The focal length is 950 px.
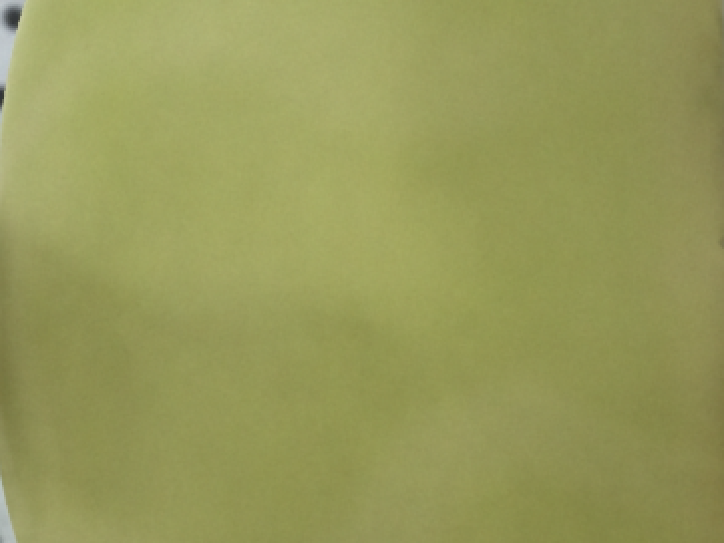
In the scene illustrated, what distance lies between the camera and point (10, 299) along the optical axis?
78 millimetres

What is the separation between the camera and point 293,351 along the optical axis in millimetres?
55

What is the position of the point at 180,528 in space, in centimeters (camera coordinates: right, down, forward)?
(-1.2, 1.7, 6.3)

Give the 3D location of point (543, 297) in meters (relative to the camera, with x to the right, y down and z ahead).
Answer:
(0.010, 0.001, 0.052)

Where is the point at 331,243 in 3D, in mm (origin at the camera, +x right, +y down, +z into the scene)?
(-2, -2, 54)

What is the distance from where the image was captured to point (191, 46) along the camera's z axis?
0.195 ft

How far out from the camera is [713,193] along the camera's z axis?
0.052 m

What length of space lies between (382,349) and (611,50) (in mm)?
20

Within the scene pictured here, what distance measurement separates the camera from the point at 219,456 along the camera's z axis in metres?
0.060

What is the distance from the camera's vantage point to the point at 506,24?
52 mm

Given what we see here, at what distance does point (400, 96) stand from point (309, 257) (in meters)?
0.010

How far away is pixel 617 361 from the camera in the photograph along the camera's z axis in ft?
0.170

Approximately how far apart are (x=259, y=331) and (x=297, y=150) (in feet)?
0.036

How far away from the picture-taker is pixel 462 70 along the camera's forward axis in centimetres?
5.2

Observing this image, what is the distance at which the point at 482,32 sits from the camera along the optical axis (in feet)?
0.172

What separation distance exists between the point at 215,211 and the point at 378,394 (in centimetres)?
1.5
